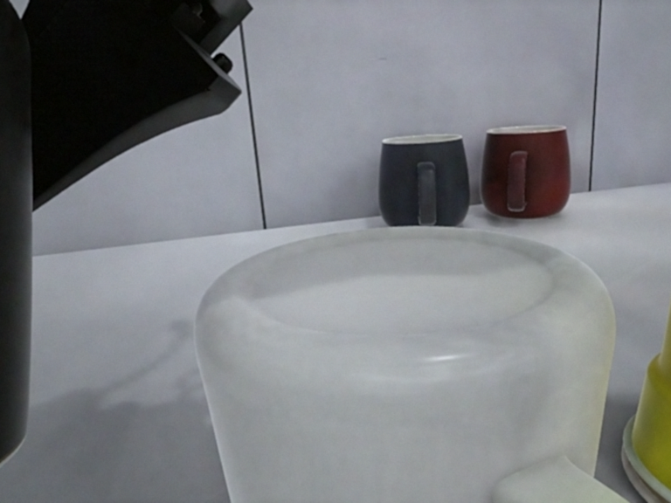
Is the width of the dark red mug at 536,179 above 40 mm? Return a boolean.
true
